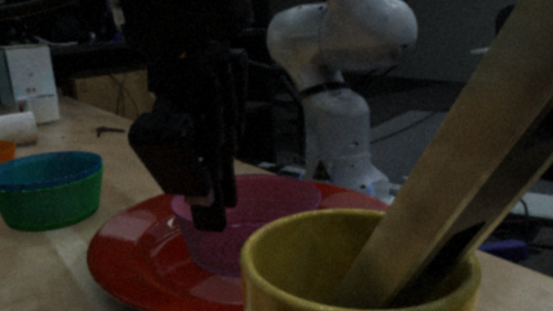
- pixel x=201, y=106 camera distance: 27 cm
- the blue green bowl at x=17, y=175 camera depth: 51 cm
- straight-line distance pixel x=432, y=120 to the blue green bowl at x=17, y=175: 143 cm
- relative depth pixel x=432, y=120 wrt pixel x=168, y=298: 139 cm
- farther from camera (pixel x=333, y=190 vs pixel x=510, y=204): pixel x=333, y=190
